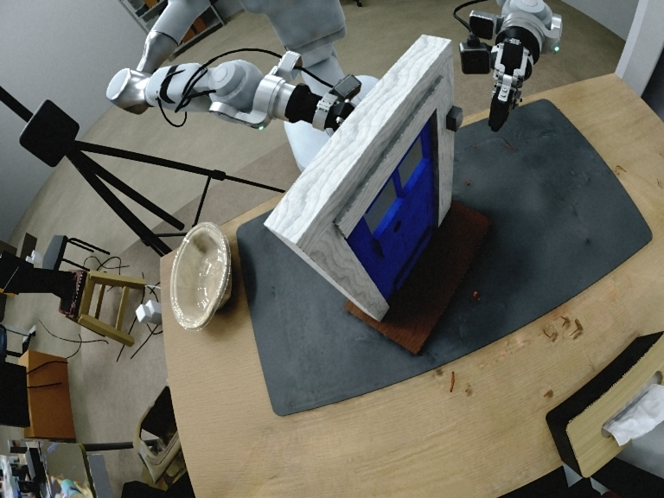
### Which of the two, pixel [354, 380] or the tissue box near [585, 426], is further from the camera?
pixel [354, 380]

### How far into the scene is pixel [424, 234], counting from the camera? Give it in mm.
approximately 440 mm

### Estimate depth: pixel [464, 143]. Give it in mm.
approximately 534 mm

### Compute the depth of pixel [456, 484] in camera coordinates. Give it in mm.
approximately 324 mm

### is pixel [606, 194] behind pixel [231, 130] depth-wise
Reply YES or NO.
NO

